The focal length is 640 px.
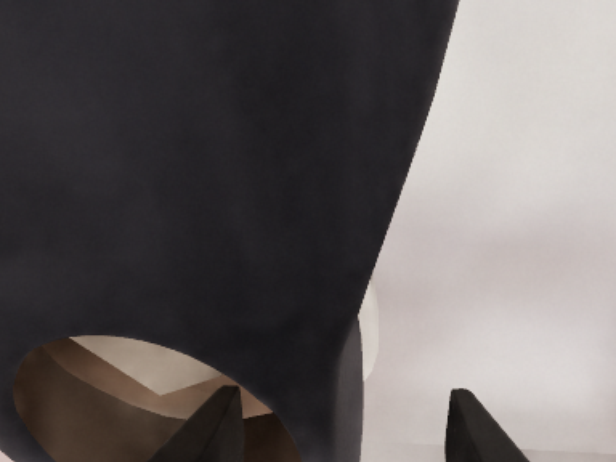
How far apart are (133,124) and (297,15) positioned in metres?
0.016

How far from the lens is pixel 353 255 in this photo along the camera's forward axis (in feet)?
0.202

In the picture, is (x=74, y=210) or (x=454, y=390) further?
(x=454, y=390)

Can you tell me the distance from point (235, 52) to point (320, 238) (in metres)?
0.020

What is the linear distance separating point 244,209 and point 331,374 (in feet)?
0.103

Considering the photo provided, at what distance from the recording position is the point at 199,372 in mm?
102

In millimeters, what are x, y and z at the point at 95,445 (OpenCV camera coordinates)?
(-42, 43, 133)

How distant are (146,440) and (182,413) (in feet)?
0.142

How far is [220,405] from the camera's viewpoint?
98 mm

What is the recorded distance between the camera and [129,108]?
0.049 metres

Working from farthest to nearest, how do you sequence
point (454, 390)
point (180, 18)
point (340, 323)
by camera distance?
point (454, 390)
point (340, 323)
point (180, 18)

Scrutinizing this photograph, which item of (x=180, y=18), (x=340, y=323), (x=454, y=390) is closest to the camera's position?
(x=180, y=18)

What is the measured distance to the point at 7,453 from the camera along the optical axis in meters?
0.104

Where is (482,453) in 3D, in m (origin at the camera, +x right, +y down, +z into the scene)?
(0.023, 0.029, 0.081)

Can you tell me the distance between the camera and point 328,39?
0.045m

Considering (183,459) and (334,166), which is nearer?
(334,166)

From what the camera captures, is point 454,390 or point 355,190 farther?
point 454,390

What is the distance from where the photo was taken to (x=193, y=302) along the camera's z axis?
67 millimetres

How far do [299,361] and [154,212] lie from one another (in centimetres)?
2.7

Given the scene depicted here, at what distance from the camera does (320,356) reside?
0.074m

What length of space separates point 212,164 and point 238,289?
0.016 metres

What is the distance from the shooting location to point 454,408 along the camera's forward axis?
99 millimetres

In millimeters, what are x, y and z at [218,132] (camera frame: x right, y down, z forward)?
(-7, -8, 50)
